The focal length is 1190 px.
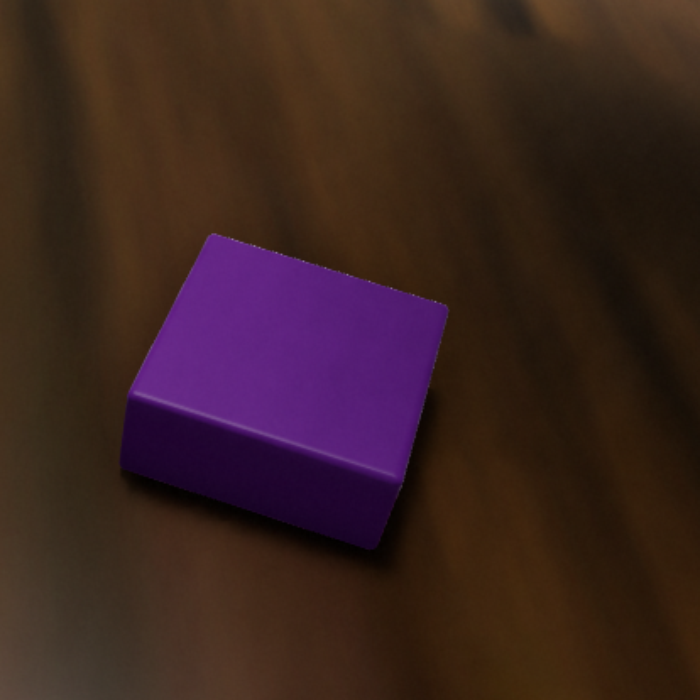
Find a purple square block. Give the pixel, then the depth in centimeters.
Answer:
(218,411), 11.2 centimeters

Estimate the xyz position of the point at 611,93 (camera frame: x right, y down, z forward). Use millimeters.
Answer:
(39, -38, 194)

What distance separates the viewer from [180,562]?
0.11 metres

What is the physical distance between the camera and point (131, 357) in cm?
13.0

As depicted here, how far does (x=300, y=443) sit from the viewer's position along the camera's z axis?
111mm

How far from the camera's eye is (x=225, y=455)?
0.11m

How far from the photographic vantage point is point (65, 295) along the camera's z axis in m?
0.14

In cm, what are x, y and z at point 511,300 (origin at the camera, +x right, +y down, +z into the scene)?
(1.9, -0.6, 15.2)

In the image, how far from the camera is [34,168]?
0.15 metres

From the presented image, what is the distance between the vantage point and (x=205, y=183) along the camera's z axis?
0.511ft

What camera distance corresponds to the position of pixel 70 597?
0.348 ft
